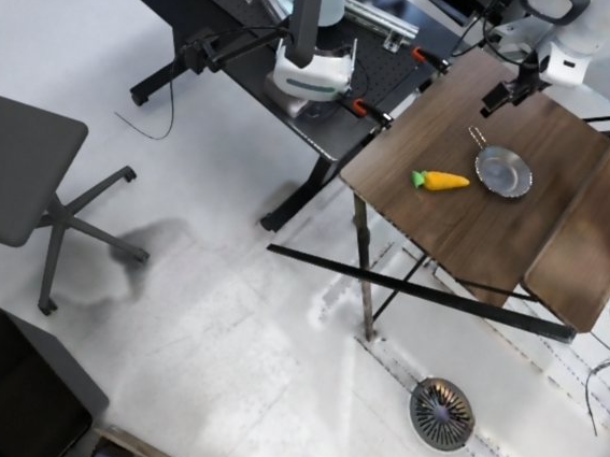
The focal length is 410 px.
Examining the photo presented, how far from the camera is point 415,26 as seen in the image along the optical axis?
1.214 metres

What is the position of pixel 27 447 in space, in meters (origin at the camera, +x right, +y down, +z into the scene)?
(-0.862, 0.673, 1.194)

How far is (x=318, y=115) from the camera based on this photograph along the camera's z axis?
1026 millimetres

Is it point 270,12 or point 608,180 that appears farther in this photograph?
point 270,12

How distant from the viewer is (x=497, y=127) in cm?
114.1

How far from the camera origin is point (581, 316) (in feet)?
2.746

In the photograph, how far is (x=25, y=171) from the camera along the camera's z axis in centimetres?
103.4

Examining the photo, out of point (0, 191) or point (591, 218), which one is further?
point (0, 191)

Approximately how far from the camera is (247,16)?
1.081 meters

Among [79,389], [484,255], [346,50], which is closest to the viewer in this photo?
[346,50]

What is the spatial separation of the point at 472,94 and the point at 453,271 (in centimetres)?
51.6

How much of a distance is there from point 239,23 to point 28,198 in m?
0.748

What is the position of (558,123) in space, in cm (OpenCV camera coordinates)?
(65.5, -28.7, 119.1)

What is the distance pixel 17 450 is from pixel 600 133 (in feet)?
6.231

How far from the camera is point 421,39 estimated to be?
3.931ft

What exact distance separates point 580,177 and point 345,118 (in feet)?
1.978

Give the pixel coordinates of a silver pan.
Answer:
(515,175)

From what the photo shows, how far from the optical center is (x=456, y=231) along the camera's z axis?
0.999m
